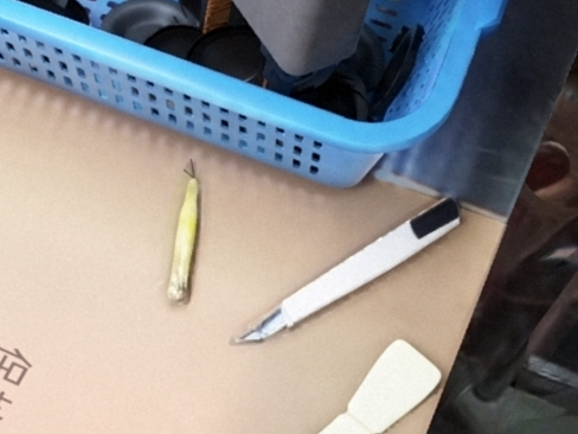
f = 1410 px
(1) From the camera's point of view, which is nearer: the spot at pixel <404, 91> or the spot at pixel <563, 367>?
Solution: The spot at pixel <404, 91>, I think.
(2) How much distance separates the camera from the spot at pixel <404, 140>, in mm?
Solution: I'd say 747 mm.
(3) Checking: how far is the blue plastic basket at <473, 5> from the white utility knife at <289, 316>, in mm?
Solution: Straight line: 204 mm.
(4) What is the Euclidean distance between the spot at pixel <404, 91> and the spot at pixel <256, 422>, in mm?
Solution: It comes to 220 mm.
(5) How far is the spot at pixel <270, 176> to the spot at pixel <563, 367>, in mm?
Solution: My estimate is 690 mm.
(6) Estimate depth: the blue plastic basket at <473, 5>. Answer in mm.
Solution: 792 mm or so.
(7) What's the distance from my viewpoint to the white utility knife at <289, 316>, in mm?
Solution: That's 815 mm.
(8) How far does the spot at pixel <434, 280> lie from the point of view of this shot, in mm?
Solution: Roughly 843 mm.
